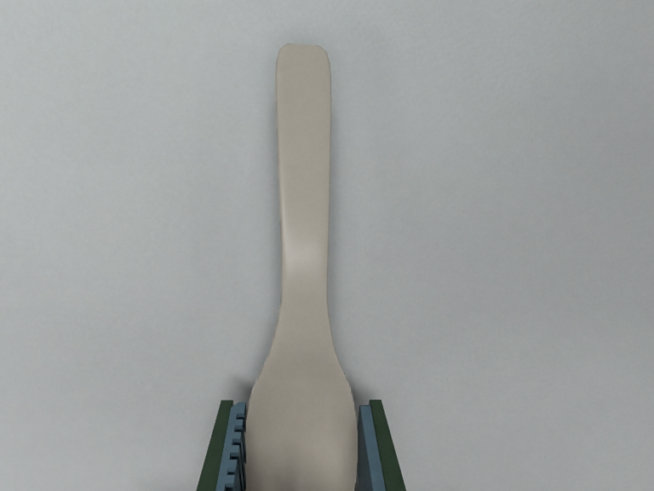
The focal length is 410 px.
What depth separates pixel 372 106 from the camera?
158 mm

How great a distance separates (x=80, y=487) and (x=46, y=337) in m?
0.059

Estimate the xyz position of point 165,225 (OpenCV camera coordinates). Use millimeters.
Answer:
(-62, -8, 152)

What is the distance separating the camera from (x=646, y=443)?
0.171 metres

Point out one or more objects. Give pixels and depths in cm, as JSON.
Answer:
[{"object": "beige spoon", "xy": [280, 455], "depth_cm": 12.7}]

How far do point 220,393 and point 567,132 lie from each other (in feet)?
0.554

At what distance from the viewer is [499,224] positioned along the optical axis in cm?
16.3

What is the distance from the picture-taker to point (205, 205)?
0.153 m

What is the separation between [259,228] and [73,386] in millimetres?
94

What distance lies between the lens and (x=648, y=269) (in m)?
0.169

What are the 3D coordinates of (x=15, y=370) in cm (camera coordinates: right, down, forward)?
(-11.9, 4.8, 14.8)

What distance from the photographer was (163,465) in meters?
0.154

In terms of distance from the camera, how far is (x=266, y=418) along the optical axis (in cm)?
12.3

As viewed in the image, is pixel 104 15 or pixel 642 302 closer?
pixel 104 15

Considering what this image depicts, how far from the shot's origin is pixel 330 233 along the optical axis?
6.20 inches

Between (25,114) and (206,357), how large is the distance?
11.5 cm
